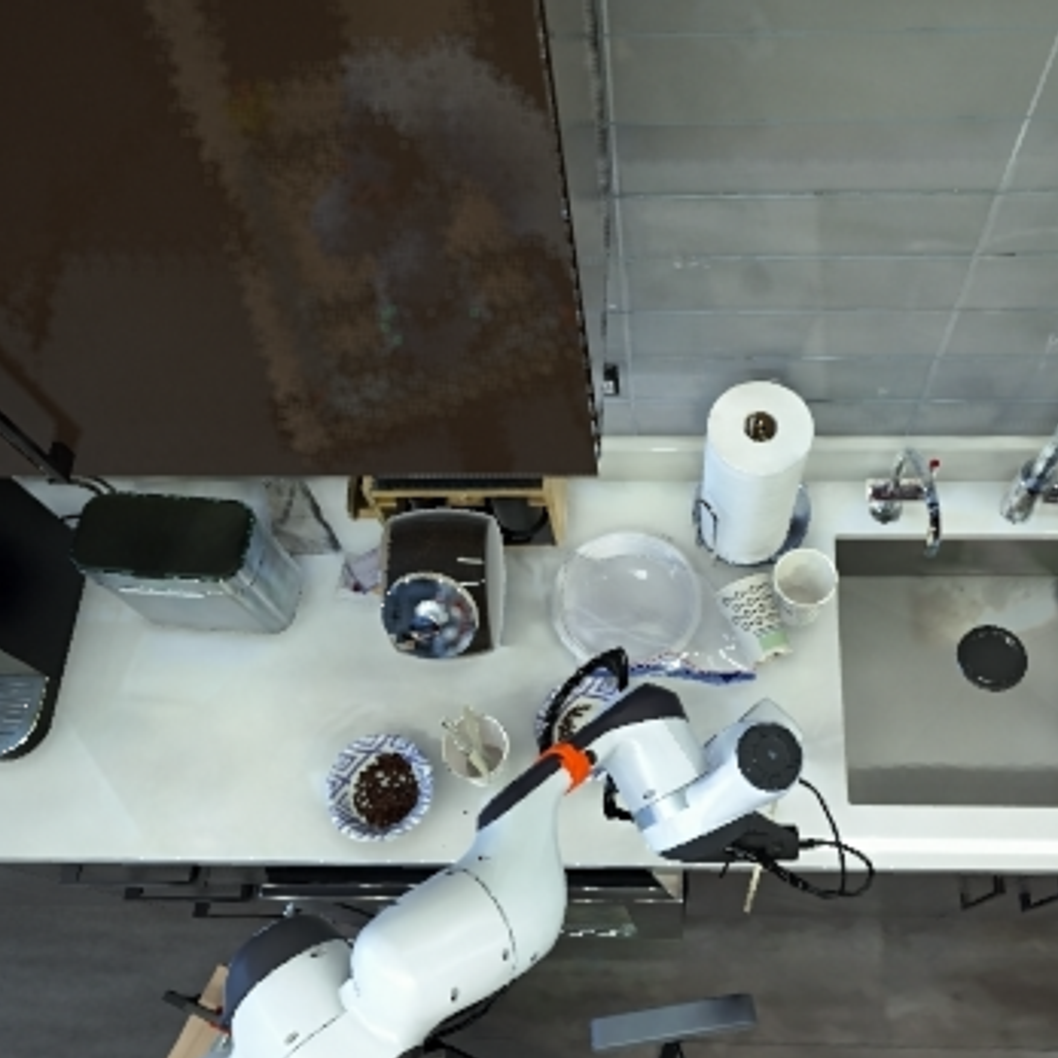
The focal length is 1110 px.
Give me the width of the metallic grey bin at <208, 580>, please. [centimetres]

~31 centimeters.

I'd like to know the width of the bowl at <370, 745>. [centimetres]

~15 centimeters.

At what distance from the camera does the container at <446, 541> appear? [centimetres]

~151 centimeters.

